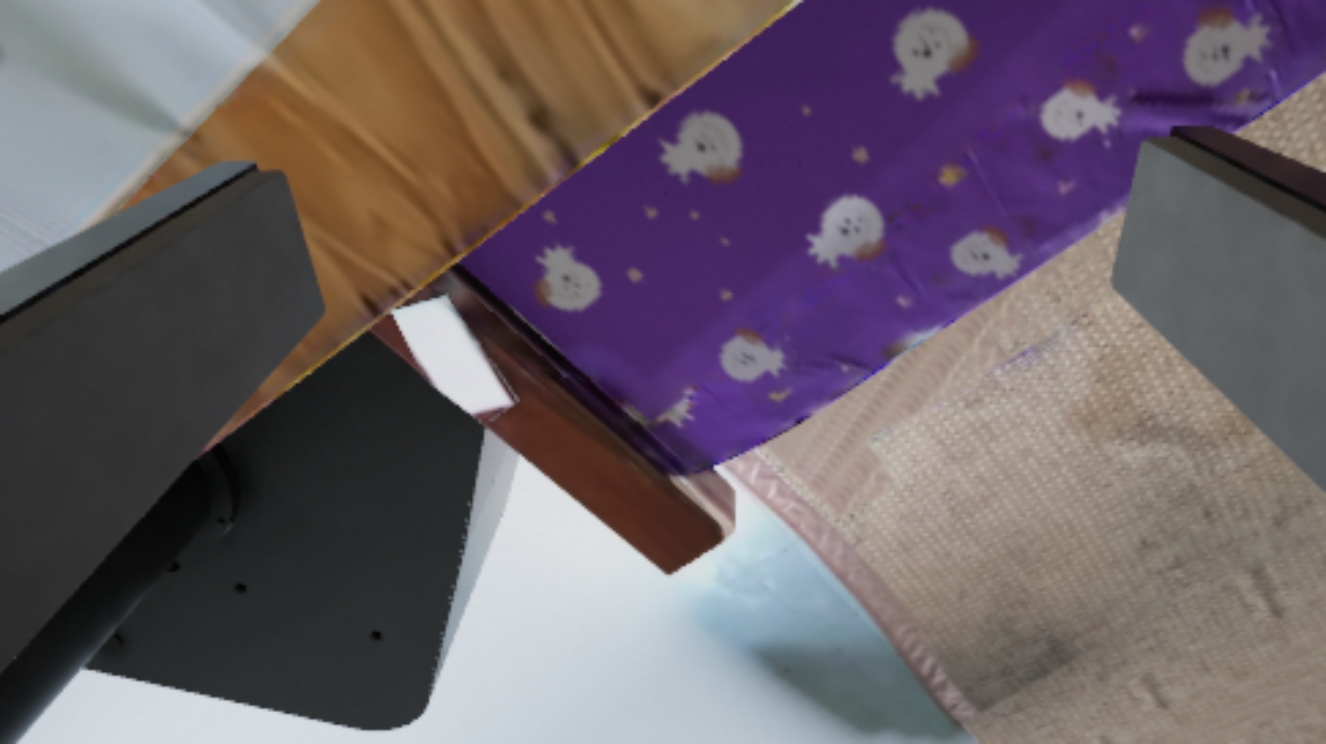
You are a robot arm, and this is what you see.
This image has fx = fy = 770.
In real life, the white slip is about 0.096 meters long.
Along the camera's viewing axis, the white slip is 0.515 meters out.
